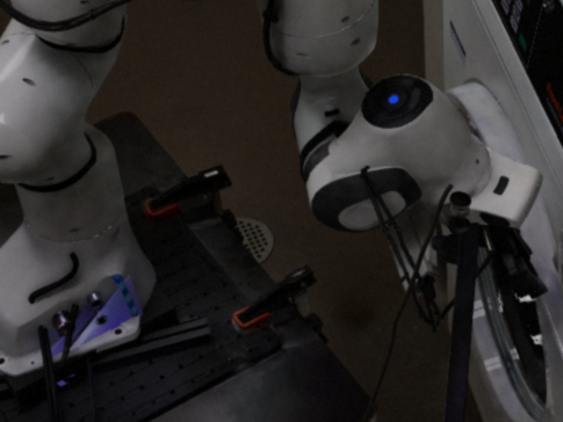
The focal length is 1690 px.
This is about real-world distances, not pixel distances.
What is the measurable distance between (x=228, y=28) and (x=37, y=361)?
1692mm

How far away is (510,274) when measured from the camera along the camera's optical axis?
1799 millimetres

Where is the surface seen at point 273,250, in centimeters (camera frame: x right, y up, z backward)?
(-1.5, -7.2, -304.0)

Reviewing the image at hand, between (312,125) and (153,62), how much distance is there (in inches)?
67.37

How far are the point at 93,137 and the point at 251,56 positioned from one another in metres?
1.648

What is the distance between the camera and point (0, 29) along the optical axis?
3.527 m

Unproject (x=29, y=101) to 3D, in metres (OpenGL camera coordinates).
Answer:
(-0.240, 0.105, -1.620)

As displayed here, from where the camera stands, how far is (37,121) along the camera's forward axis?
1.620m

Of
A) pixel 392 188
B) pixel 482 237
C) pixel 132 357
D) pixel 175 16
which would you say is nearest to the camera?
pixel 392 188

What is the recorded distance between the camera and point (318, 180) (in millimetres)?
1704

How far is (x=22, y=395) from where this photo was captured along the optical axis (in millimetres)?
1862

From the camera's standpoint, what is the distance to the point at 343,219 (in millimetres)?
1711

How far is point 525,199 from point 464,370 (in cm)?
39.9

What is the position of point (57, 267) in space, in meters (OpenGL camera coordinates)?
(-0.242, -0.061, -1.832)

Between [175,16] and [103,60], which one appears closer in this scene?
[103,60]

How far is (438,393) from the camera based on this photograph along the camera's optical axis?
2.794 metres

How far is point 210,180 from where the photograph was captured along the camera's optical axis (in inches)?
81.28

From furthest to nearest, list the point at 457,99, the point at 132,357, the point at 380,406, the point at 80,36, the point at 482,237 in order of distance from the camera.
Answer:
the point at 380,406
the point at 457,99
the point at 132,357
the point at 482,237
the point at 80,36

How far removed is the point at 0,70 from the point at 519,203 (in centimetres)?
53.4

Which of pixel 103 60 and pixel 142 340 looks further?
pixel 142 340

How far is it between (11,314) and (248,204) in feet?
4.283

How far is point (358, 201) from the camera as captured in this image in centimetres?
168.6

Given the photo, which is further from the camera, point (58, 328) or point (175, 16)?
point (175, 16)
